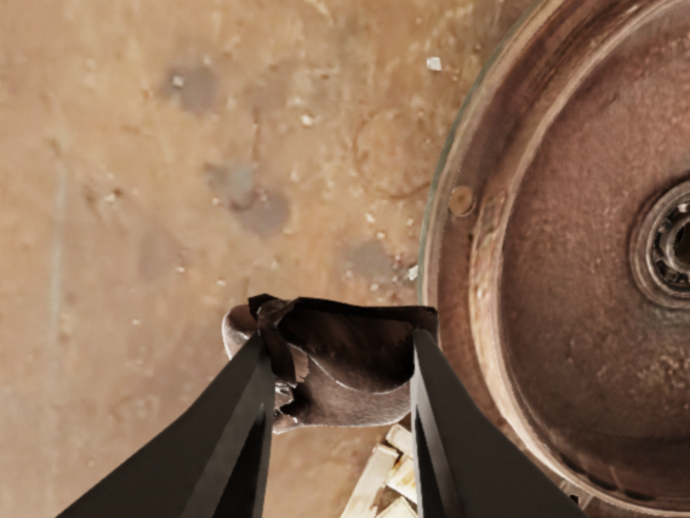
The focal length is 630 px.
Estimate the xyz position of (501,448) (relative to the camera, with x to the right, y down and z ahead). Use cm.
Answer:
(2.2, 2.6, 8.6)

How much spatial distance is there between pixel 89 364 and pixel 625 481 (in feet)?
0.57

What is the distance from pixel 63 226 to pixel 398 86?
0.346ft

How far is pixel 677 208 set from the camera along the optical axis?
8.19 inches

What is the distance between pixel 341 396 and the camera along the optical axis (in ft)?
0.48

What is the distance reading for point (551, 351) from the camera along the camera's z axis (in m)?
0.20

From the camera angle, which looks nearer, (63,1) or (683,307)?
(63,1)

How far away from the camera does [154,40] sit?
0.569ft

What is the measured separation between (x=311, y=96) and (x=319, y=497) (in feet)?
0.46

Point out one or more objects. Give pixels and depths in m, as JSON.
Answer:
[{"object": "flat cream rectangular strip", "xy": [381, 461], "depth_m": 0.224}]

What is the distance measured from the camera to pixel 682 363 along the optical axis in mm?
218

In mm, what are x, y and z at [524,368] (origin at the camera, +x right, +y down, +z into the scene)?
(57, 35, 199)

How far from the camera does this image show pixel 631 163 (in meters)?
0.20

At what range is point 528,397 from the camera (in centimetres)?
19.8

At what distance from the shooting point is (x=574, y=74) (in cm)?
15.7

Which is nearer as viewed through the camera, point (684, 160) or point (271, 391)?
point (271, 391)
